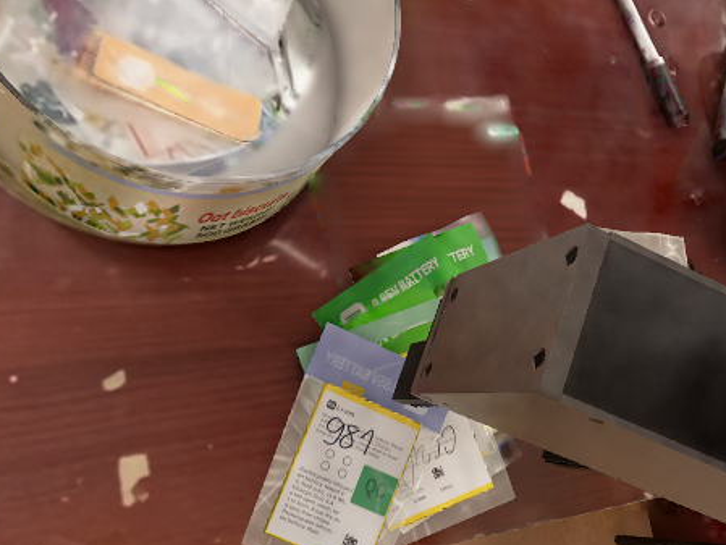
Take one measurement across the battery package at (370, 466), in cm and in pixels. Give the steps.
Physical size ≈ 7.7 cm
Endpoints: (283, 433), (418, 484)
Apparent size = √((418 − 283)² + (484 − 433)²) = 144 px
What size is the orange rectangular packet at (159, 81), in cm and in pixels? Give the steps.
Physical size ≈ 8.8 cm
Endpoints: (95, 55), (261, 124)
Apparent size = √((261 − 95)² + (124 − 55)²) = 180 px
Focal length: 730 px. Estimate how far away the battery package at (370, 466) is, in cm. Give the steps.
Depth = focal length × physical size / apparent size = 730 × 7.7 / 144 = 39.0 cm
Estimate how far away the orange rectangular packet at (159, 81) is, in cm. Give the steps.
Depth = focal length × physical size / apparent size = 730 × 8.8 / 180 = 35.7 cm
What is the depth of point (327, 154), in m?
0.325
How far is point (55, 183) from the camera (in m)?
0.337
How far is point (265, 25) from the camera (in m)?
0.399
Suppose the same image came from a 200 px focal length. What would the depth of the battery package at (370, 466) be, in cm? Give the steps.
Depth = focal length × physical size / apparent size = 200 × 7.7 / 144 = 10.7 cm
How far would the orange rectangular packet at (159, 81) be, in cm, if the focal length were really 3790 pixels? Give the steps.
Depth = focal length × physical size / apparent size = 3790 × 8.8 / 180 = 185.3 cm
